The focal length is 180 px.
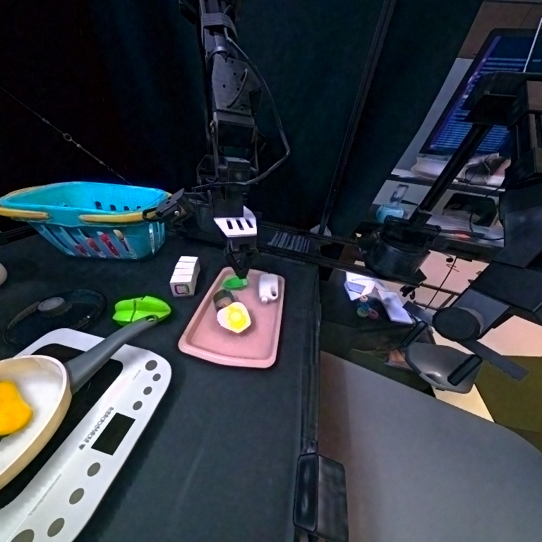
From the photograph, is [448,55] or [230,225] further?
[448,55]

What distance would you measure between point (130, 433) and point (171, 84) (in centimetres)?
78.3

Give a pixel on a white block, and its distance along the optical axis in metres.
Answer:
(179, 281), 0.336 metres

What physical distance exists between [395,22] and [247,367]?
73.9 cm

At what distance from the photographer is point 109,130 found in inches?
23.46

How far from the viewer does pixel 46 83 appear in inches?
17.52

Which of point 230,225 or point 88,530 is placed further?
point 230,225

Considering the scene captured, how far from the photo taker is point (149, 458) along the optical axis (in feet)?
0.600

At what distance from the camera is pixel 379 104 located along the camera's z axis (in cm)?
45.5

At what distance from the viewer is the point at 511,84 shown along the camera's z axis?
0.787 feet

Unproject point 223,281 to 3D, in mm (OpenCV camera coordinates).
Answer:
(-107, 25, 402)

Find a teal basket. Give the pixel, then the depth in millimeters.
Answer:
[36,201], 367 millimeters

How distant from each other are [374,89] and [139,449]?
0.782m

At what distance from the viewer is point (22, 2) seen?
15.22 inches

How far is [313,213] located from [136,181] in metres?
0.701

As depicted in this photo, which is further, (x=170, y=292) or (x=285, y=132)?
(x=285, y=132)

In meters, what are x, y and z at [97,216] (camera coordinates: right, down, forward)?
(-0.309, -0.098, 0.319)

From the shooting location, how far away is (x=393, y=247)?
44.4 centimetres

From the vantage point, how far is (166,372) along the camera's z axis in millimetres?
224

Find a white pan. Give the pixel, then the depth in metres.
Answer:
(48, 383), 0.190 metres
